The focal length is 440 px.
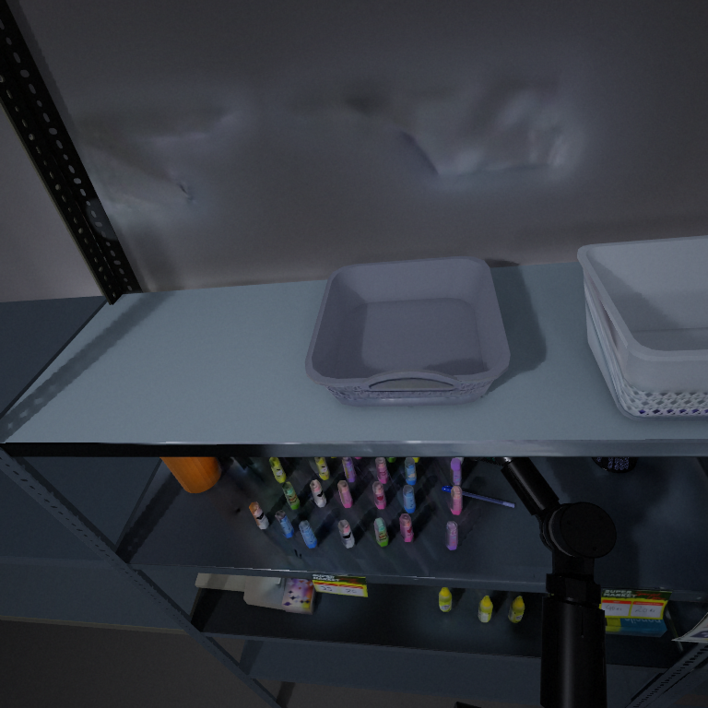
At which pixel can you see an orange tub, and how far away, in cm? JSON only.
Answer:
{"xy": [193, 479], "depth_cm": 92.9}

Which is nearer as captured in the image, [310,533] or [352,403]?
[352,403]

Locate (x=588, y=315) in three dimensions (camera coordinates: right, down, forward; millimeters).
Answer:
(303, -49, 568)

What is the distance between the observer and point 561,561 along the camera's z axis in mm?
616

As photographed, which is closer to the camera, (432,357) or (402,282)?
(432,357)

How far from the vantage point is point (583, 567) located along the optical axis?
56.0 cm

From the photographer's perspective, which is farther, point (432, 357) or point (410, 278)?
point (410, 278)

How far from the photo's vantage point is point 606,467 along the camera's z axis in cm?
86.6

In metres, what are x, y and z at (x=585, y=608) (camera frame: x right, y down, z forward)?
(0.298, 0.328, 0.565)

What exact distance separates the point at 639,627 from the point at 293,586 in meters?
0.796

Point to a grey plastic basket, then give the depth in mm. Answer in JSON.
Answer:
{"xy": [401, 312], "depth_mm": 711}

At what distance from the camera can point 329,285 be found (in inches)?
27.04

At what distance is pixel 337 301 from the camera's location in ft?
2.299

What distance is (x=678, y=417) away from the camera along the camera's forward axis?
480 millimetres

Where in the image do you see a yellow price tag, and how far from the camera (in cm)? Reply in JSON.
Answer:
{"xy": [328, 585], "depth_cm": 82.2}

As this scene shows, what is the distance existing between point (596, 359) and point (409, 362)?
24.1 centimetres

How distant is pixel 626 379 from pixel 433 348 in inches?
9.67

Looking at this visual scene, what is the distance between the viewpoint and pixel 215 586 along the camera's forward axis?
3.899 feet

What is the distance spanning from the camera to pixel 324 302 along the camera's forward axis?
0.651m

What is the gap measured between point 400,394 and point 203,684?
193.0cm
